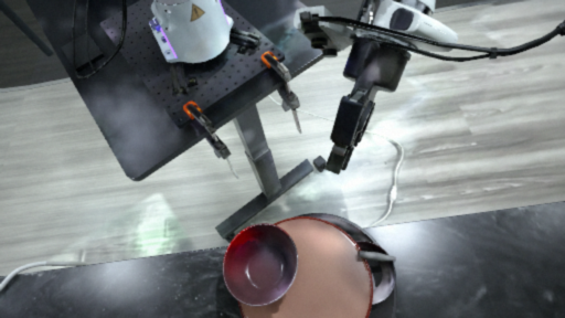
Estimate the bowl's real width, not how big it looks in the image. 10.5 cm.
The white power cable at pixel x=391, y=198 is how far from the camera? 141.5 cm.
